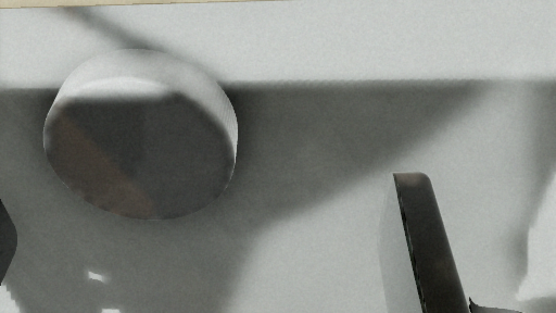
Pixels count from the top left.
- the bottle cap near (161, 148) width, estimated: 3.8 cm
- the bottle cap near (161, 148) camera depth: 11.4 cm
